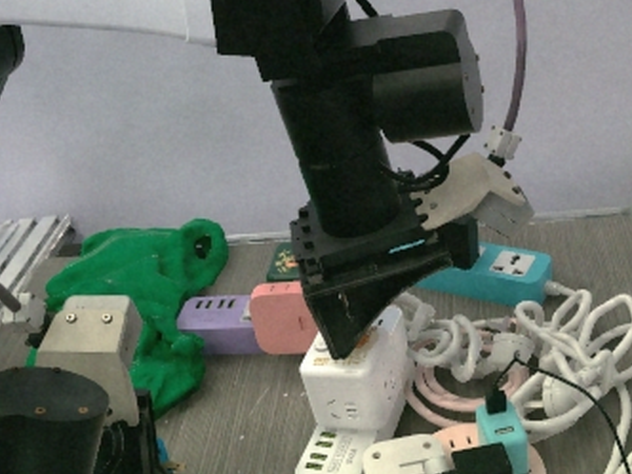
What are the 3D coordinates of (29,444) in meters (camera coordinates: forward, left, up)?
(0.395, 0.127, -0.093)

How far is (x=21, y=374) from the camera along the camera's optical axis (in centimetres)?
43.0

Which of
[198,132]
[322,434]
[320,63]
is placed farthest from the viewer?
[198,132]

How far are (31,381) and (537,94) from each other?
66.1 centimetres

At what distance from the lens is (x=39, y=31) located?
95.7 centimetres

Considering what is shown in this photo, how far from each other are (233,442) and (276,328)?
0.329 feet

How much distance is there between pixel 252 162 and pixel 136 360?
309 mm

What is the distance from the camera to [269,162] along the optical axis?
101.0 centimetres

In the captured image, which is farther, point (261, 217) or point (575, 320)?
point (261, 217)

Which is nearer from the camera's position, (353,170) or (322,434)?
(353,170)

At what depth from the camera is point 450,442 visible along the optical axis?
62.7 centimetres

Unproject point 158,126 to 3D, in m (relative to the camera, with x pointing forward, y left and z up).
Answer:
(1.002, 0.177, 0.125)

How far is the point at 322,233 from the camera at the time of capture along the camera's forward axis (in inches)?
22.68

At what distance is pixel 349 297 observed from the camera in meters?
0.594

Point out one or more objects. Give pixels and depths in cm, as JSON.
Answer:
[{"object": "white cube plug", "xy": [335, 396], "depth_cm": 62.8}]

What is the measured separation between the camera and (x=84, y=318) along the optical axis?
503mm

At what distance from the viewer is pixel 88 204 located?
1.072 m

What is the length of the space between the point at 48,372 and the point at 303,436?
0.298m
